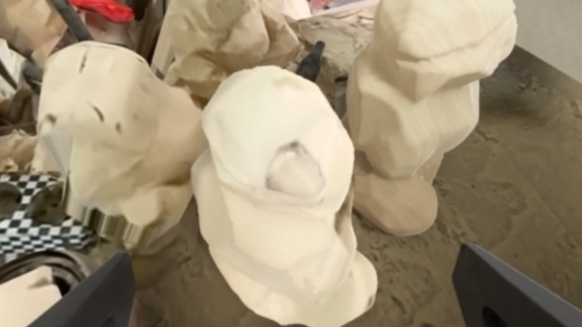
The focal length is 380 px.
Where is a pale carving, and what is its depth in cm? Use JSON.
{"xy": [113, 99], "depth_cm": 23.5}
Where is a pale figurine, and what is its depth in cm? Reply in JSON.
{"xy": [272, 117], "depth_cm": 13.4}
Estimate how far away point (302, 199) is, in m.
0.143
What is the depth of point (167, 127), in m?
0.259
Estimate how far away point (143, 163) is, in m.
0.256
